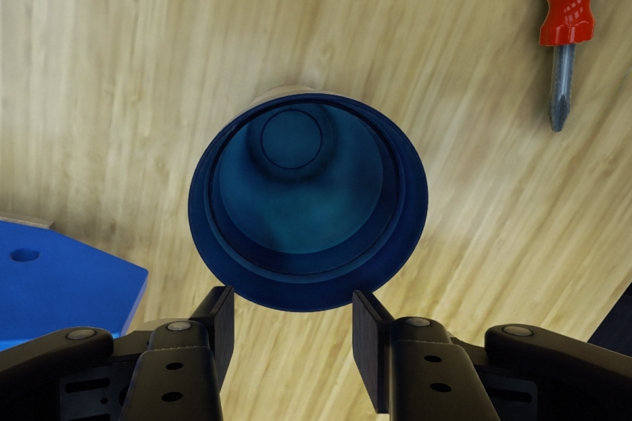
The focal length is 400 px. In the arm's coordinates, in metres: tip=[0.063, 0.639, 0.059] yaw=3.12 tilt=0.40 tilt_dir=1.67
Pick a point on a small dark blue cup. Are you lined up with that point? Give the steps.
Small dark blue cup: pixel (319, 164)
Where the gripper would land: (282, 201)
Offset right in the picture ≈ 0.023 m
Offset up in the picture ≈ 0.013 m
Picture right, in the arm's axes = (cos(yaw), sin(yaw)) = (cos(3.12), sin(3.12)) = (-1.000, 0.022)
Picture up, in the arm's axes = (-sin(yaw), cos(yaw)) = (-0.022, -1.000)
Move = offset right × picture right + offset up × picture up = 0.023 × (-1.000, 0.022) + 0.013 × (-0.022, -1.000) = (-0.023, -0.012) m
Target = tip + move = (0.063, 0.639) + (-0.023, -0.012) = (0.040, 0.627) m
Length of the move = √((-0.023)² + (-0.012)²) = 0.026 m
Lined up (within 0.02 m)? 0.026 ≥ 0.02, so no
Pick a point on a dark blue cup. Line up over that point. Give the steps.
Dark blue cup: pixel (416, 189)
Where the gripper would land: (282, 201)
Offset right in the picture ≈ 0.046 m
Offset up in the picture ≈ 0.035 m
Picture right, in the arm's axes = (cos(yaw), sin(yaw)) = (cos(3.12), sin(3.12)) = (-1.000, 0.022)
Picture up, in the arm's axes = (-sin(yaw), cos(yaw)) = (-0.022, -1.000)
Move = offset right × picture right + offset up × picture up = 0.046 × (-1.000, 0.022) + 0.035 × (-0.022, -1.000) = (-0.047, -0.034) m
Target = tip + move = (0.063, 0.639) + (-0.047, -0.034) = (0.016, 0.605) m
Length of the move = √((-0.047)² + (-0.034)²) = 0.058 m
Lined up to begin with (within 0.02 m)? 0.058 ≥ 0.02, so no
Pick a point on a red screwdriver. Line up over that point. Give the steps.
Red screwdriver: pixel (570, 27)
Where the gripper would land: (282, 201)
Offset right in the picture ≈ 0.153 m
Offset up in the picture ≈ 0.089 m
Picture right, in the arm's axes = (cos(yaw), sin(yaw)) = (cos(3.12), sin(3.12)) = (-1.000, 0.022)
Picture up, in the arm's axes = (-sin(yaw), cos(yaw)) = (-0.022, -1.000)
Move = offset right × picture right + offset up × picture up = 0.153 × (-1.000, 0.022) + 0.089 × (-0.022, -1.000) = (-0.155, -0.086) m
Target = tip + move = (0.063, 0.639) + (-0.155, -0.086) = (-0.092, 0.553) m
Length of the move = √((-0.155)² + (-0.086)²) = 0.177 m
Lined up to begin with (within 0.02 m)? 0.177 ≥ 0.02, so no
